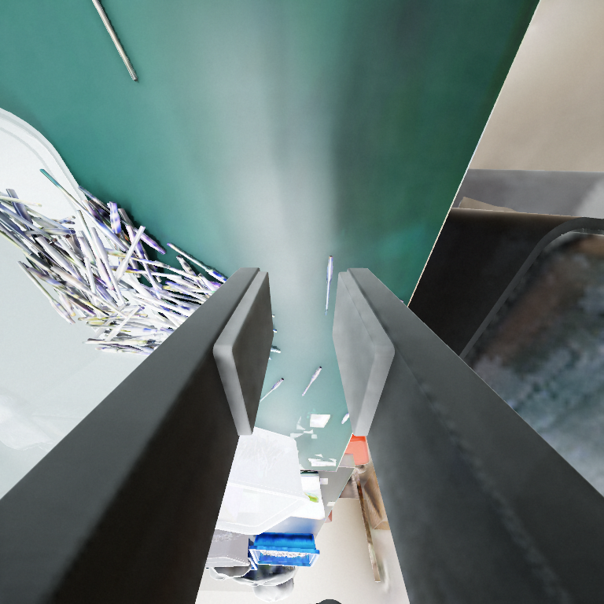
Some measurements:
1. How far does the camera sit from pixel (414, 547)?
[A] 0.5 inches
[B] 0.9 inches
B
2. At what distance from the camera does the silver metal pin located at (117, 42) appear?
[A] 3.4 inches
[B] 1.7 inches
A
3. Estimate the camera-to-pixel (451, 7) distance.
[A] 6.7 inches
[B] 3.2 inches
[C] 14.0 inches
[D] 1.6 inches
B
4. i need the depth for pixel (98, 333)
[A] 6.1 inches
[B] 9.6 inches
A
